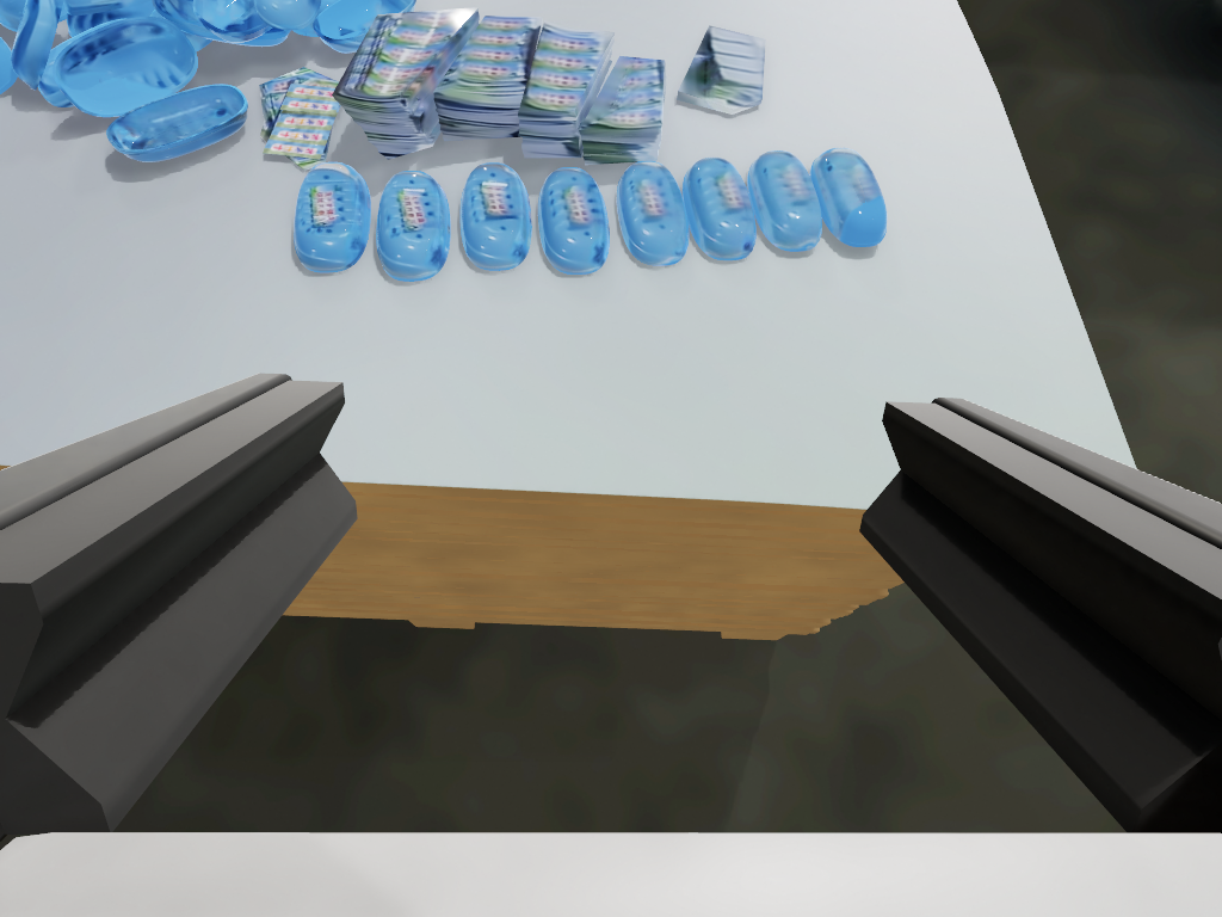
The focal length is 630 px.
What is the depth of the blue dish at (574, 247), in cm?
53.1
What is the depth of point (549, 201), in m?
0.524
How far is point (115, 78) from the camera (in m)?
0.556
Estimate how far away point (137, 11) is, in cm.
60.7
